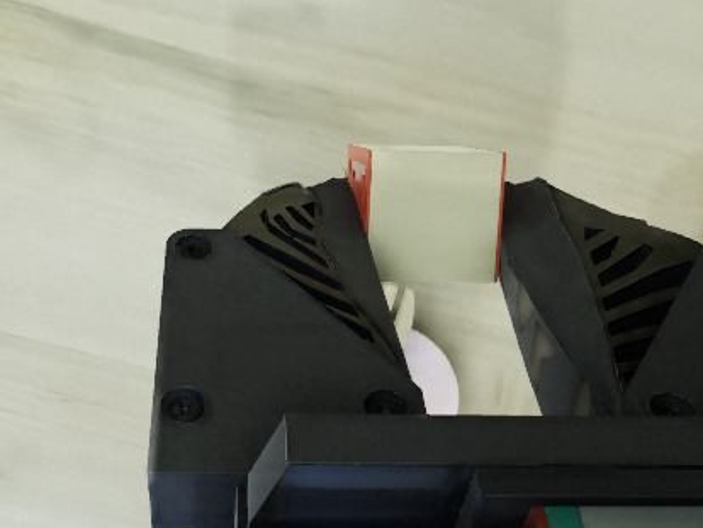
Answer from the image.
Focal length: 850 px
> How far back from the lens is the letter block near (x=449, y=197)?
Roughly 7.4 inches from the viewpoint.
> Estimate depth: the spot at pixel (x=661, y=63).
About 12.8 inches from the camera.
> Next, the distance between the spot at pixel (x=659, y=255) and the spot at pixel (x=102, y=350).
My estimate is 9.8 inches.
